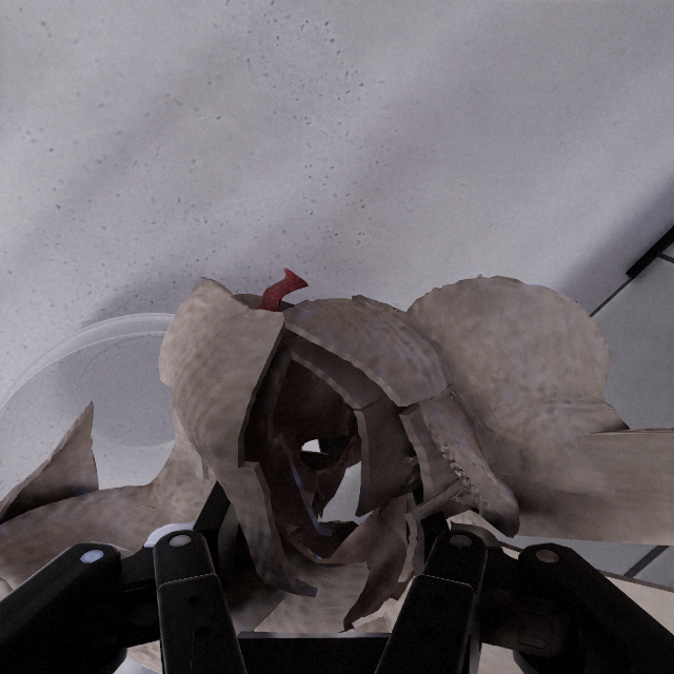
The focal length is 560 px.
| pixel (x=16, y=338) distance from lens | 38.0 cm |
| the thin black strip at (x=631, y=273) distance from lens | 55.4 cm |
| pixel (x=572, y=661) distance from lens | 12.3 cm |
